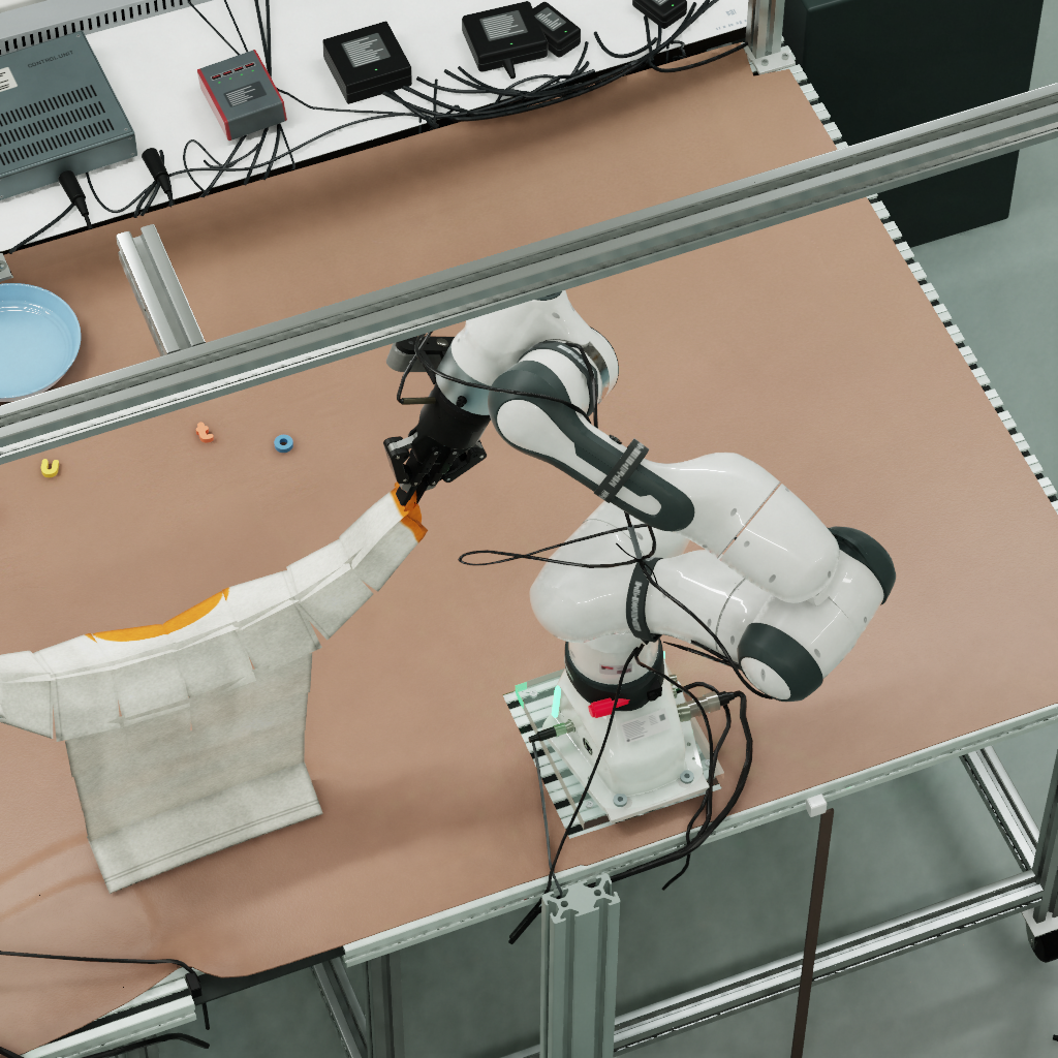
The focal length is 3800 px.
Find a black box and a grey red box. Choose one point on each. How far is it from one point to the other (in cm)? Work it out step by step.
Black box: pixel (350, 54), depth ~ 543.5 cm
Grey red box: pixel (241, 75), depth ~ 540.1 cm
Difference in the image plane ~ 15.8 cm
Depth difference = 543.5 - 540.1 = 3.4 cm
Straight-line distance = sqrt(difference in the image plane**2 + depth difference**2) = sqrt(15.8**2 + 3.4**2) = 16.2 cm
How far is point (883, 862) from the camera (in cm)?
554.4
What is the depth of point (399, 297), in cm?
371.8
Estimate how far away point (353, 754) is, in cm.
476.6
